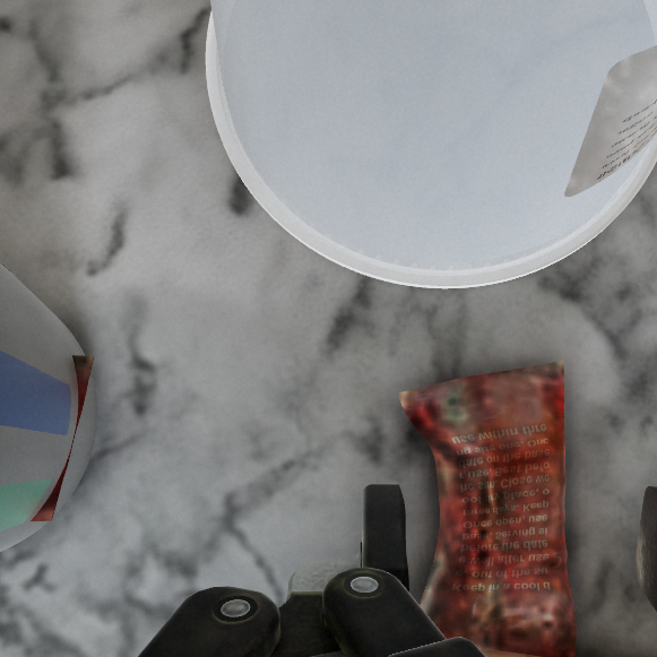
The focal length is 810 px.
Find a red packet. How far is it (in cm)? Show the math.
Position in the image: (486, 450)
Opposite edges: (481, 374), (494, 650)
Apparent size = √((494 - 481)² + (650 - 374)²) = 276 px
Actual size ≈ 6.1 cm
Depth = focal length × actual size / apparent size = 810 × 6.1 / 276 = 17.9 cm
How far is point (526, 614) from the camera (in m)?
0.177
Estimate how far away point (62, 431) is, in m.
0.153
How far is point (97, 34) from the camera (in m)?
0.201
